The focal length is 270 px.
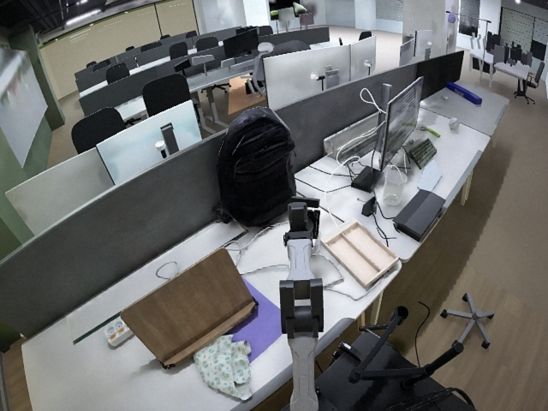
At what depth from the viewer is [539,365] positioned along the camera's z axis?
0.970m

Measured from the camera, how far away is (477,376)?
1094 mm

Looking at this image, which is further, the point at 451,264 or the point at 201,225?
the point at 451,264

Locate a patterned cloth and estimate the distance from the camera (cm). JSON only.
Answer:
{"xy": [229, 363], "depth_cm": 75.8}

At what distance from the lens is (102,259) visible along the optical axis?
3.173 ft

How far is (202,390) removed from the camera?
0.712m

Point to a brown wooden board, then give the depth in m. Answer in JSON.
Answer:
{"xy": [196, 300], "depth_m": 0.803}

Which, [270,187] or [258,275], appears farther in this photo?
[270,187]

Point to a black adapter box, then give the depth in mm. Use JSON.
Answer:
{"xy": [366, 179], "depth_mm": 1365}

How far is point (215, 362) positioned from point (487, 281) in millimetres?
1937

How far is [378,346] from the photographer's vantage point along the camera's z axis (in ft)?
1.918

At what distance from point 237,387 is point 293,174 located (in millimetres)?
955

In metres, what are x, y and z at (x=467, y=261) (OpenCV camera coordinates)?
(1.478, 0.429, 1.711)

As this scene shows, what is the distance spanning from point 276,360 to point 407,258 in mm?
643

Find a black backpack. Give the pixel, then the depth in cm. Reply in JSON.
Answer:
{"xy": [250, 170], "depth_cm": 106.8}

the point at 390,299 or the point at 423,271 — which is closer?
the point at 390,299

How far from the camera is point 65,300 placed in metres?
0.905

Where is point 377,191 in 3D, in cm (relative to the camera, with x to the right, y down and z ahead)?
(52.4, -7.2, 132.8)

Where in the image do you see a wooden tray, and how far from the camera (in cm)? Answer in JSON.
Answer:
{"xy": [366, 265], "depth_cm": 100.4}

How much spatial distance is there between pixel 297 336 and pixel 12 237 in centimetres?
191.1

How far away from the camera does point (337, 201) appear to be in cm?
130.1

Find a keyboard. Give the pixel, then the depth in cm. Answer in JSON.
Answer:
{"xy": [424, 150], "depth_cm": 153.8}

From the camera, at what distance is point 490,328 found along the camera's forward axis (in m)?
1.291
